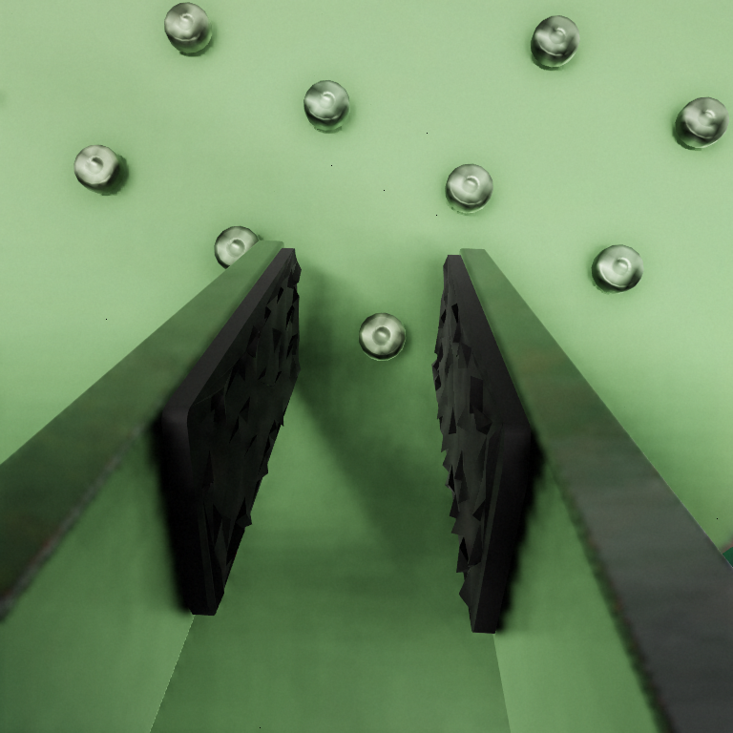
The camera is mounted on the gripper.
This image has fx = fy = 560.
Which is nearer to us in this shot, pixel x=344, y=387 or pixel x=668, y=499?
Pixel x=668, y=499.
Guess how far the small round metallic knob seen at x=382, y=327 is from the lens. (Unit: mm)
102 millimeters.
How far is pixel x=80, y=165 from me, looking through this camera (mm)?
105 millimeters.
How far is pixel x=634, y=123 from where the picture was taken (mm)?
107 millimeters.
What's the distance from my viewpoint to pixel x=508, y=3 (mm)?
109 millimeters.
